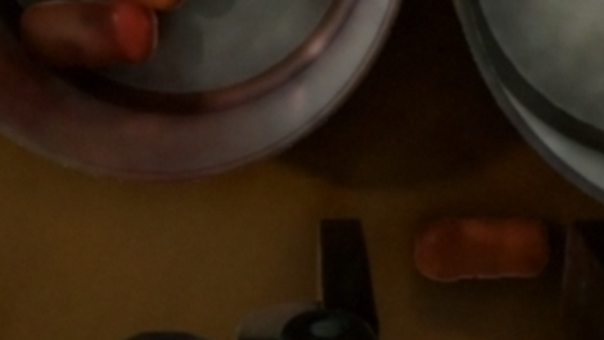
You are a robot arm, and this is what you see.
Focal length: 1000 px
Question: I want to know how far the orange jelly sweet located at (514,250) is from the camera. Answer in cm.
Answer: 17.8 centimeters

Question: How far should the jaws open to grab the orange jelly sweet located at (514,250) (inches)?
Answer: 0.4 inches

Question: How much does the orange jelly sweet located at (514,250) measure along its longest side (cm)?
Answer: 2.4 centimeters

